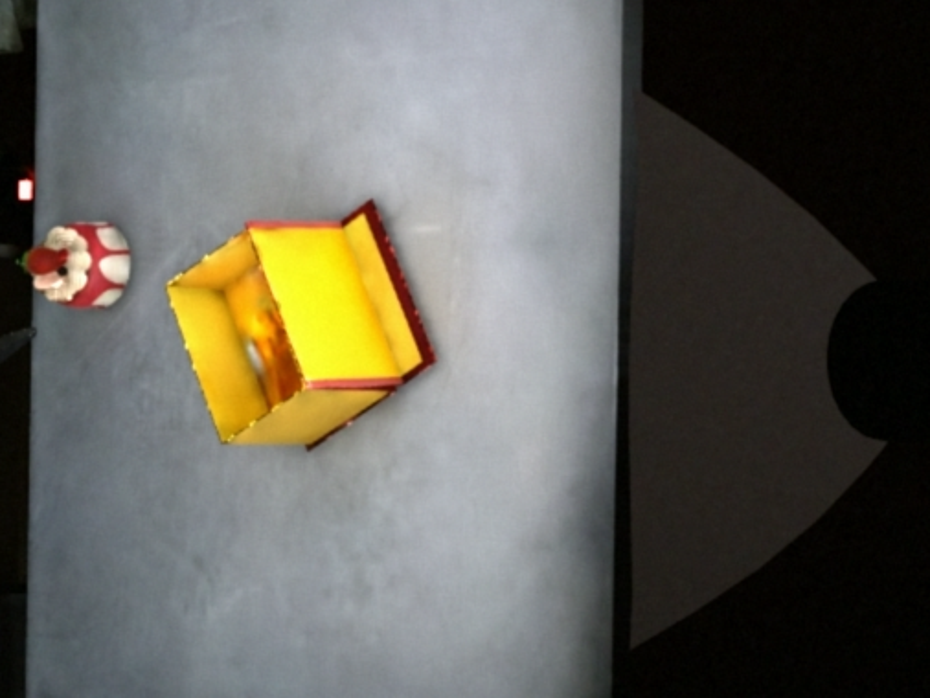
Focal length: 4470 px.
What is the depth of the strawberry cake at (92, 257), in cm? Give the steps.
Actual span ≈ 7.6 cm
Endpoints: (46, 296), (121, 234)
Apparent span = √((121 − 46)² + (296 − 234)²) = 97 px
Distance from the camera = focal length × actual span ÷ apparent span = 4470 × 7.6 ÷ 97 = 350.2 cm
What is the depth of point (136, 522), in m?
3.477
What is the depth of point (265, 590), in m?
3.392
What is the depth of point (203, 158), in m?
3.446
